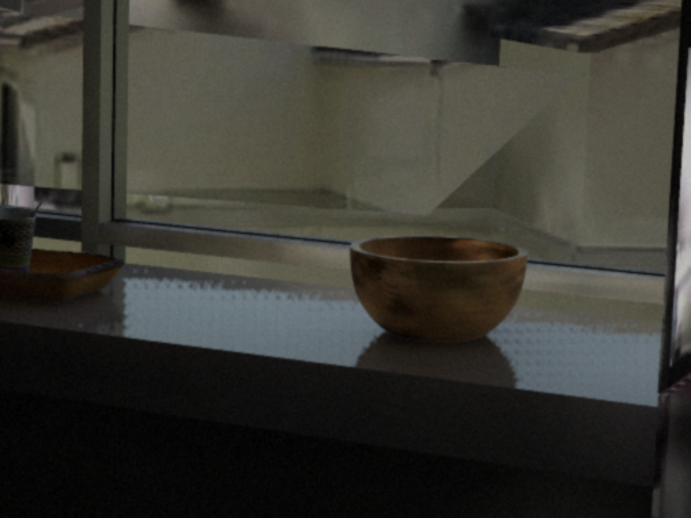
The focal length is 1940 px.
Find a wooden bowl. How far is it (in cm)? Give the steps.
Location: (429, 275)
Endpoints: (353, 284), (520, 293)
Size in pixels = sqrt((520 - 353)^2 + (293 - 284)^2) = 167 px
Real size ≈ 27.5 cm
Depth = focal length * real size / size in pixels = 1940 * 27.5 / 167 = 319.5 cm
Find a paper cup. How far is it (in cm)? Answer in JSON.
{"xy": [17, 229], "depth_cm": 353.5}
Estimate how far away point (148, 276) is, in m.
3.754
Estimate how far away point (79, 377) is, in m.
3.215
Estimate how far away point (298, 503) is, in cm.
369.6
